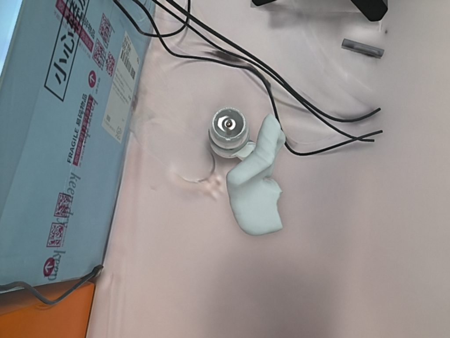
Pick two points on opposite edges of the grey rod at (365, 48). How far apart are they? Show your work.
Real size ≈ 6.1 cm
Opposite edges: (342, 42), (383, 53)
Size in the image = √((383 − 342)² + (53 − 42)²) = 42 px
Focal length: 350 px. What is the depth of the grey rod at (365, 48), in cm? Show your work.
Depth = focal length × real size / size in the image = 350 × 6.1 / 42 = 50.8 cm
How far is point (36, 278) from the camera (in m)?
0.321
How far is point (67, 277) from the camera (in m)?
0.380
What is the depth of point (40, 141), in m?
0.299
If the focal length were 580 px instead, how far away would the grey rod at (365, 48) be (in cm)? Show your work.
Depth = focal length × real size / size in the image = 580 × 6.1 / 42 = 84.2 cm
